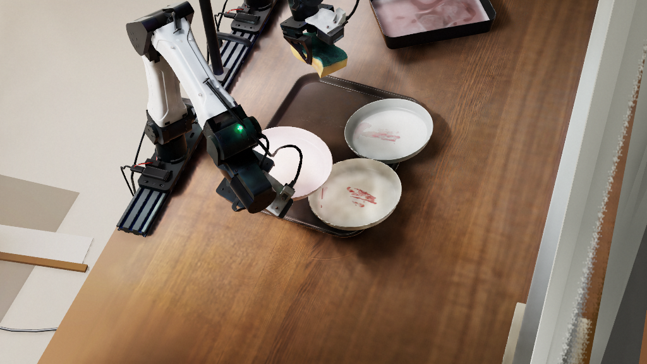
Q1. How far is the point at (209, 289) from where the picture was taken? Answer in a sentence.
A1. Its depth is about 1.9 metres.

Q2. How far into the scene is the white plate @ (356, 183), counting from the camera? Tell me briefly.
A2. Roughly 2.0 metres from the viewpoint.

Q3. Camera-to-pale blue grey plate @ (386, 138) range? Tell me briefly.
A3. Roughly 2.1 metres from the viewpoint.

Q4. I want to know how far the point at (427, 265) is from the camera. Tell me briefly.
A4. 1.9 metres.

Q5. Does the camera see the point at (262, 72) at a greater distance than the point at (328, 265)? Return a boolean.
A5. True

